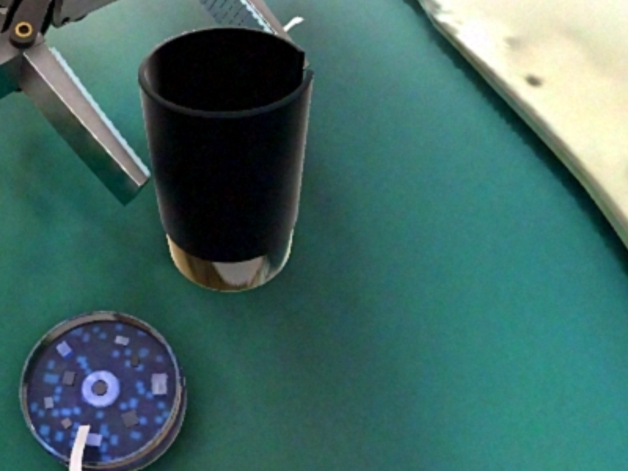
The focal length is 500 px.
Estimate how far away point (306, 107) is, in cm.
17.1
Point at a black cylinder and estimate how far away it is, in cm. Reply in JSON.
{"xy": [211, 211], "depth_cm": 17.7}
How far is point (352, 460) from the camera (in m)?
0.174
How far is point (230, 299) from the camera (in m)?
0.220
